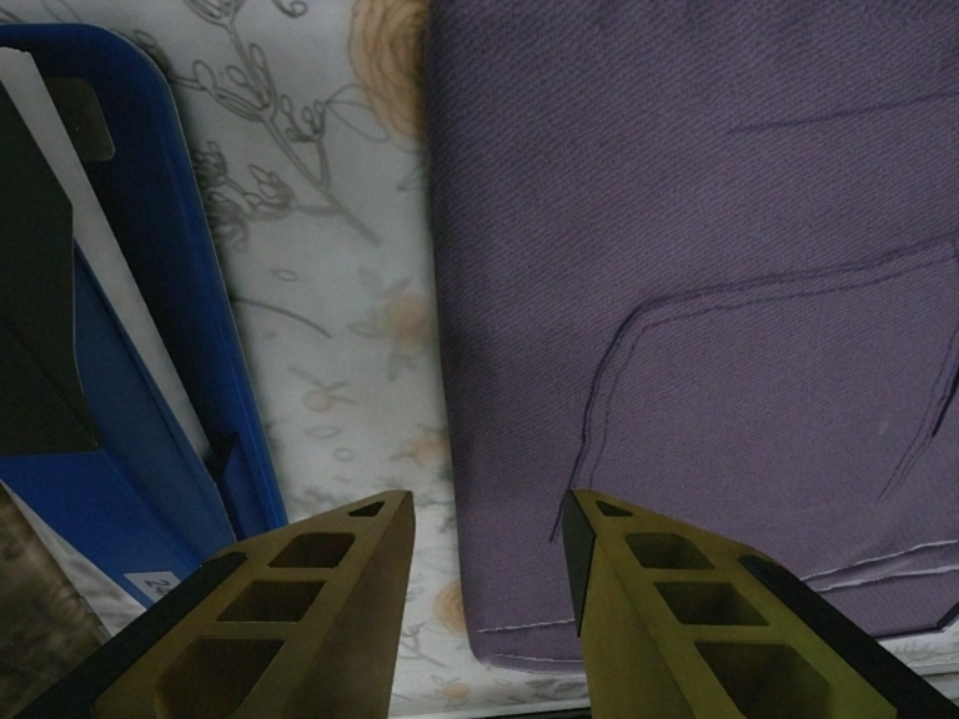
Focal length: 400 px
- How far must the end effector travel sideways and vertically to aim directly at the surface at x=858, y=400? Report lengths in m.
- 0.121 m to the right, then 0.002 m up
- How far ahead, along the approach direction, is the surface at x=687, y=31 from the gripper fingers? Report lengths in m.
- about 0.044 m
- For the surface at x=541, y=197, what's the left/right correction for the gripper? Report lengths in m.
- 0.012 m to the right
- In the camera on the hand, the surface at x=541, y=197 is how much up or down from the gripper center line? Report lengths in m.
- 0.064 m up
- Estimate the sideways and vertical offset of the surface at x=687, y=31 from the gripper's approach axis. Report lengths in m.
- 0.042 m to the right, then 0.098 m up
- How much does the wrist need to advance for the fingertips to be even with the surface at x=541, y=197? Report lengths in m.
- about 0.041 m
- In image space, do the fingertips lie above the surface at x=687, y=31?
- no
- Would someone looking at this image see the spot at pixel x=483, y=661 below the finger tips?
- yes
